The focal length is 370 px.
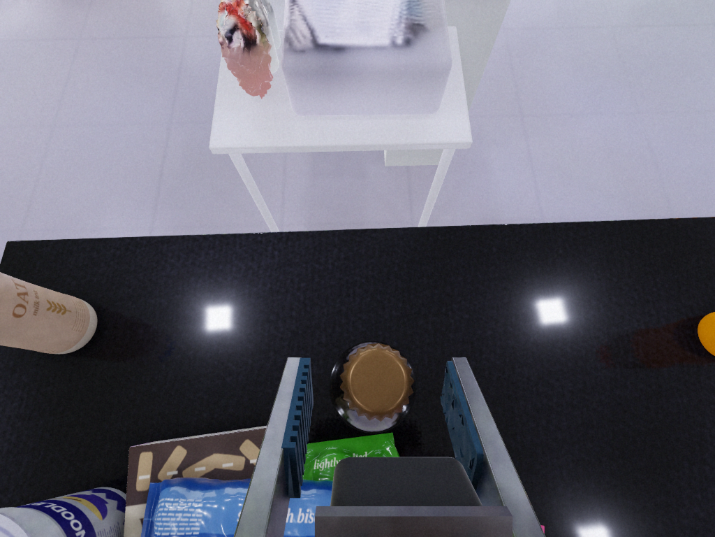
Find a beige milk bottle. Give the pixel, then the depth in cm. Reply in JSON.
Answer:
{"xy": [48, 331], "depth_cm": 29.7}

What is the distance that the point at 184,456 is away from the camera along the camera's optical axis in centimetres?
28.4

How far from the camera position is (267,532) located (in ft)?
0.29

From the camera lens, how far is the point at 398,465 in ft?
0.21

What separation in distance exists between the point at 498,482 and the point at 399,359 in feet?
0.20

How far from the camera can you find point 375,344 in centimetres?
16.2

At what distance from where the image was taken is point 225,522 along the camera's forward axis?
9.35 inches

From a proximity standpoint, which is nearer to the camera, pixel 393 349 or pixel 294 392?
pixel 294 392

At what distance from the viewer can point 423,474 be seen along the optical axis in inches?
2.46

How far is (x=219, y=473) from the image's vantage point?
28.0cm

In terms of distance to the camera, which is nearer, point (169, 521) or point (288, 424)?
point (288, 424)

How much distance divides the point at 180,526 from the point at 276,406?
0.19 metres

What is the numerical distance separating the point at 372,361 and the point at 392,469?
90 millimetres

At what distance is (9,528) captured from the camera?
0.660 feet

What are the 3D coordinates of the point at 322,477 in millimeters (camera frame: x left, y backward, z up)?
(27, -280, -158)

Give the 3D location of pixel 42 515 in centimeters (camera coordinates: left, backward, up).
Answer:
(19.3, -22.7, -15.1)

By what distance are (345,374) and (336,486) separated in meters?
0.09

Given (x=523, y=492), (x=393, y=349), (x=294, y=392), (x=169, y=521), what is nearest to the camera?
(x=523, y=492)
